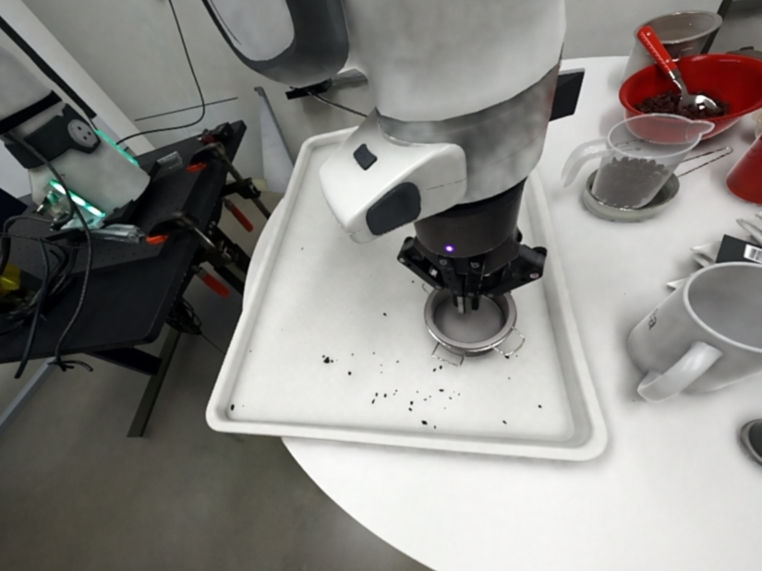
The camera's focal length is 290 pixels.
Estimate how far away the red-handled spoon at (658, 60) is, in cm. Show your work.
Physical size ≈ 14.0 cm
Edges: (636, 34), (696, 105)
Size in pixels = √((696 - 636)² + (105 - 34)²) = 93 px
Depth = focal length · physical size / size in pixels = 290 · 14.0 / 93 = 43.7 cm
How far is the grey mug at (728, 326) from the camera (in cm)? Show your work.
Physical size ≈ 9.3 cm
Edges: (705, 267), (748, 377)
Size in pixels = √((748 - 705)² + (377 - 267)²) = 118 px
Depth = focal length · physical size / size in pixels = 290 · 9.3 / 118 = 22.9 cm
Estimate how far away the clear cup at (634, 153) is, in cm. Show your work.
Physical size ≈ 8.8 cm
Edges: (609, 131), (666, 180)
Size in pixels = √((666 - 609)² + (180 - 131)²) = 75 px
Depth = focal length · physical size / size in pixels = 290 · 8.8 / 75 = 34.0 cm
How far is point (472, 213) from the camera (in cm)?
17.1
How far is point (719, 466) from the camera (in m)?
0.25
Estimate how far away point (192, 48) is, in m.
1.35
